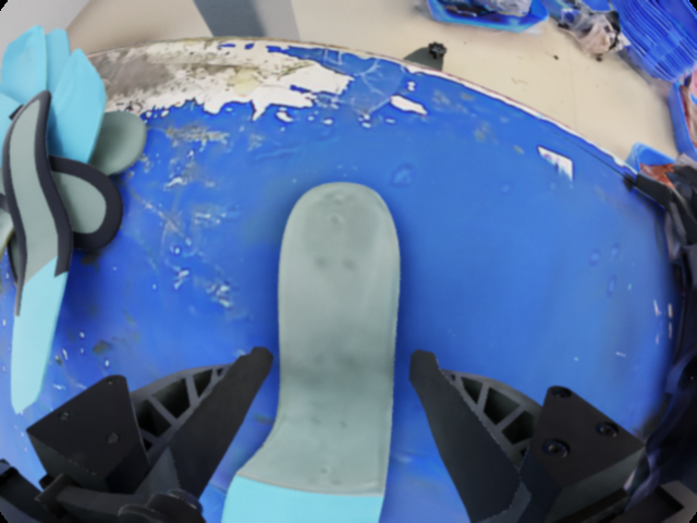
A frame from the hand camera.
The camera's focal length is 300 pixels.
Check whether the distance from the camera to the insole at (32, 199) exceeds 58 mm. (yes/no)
yes
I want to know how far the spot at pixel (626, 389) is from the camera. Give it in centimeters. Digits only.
12.2
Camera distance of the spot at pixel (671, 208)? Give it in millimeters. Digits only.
116
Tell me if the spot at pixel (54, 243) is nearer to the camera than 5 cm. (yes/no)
no
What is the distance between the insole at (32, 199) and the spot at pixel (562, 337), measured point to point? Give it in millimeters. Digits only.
335
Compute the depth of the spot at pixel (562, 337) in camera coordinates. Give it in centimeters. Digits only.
13.0
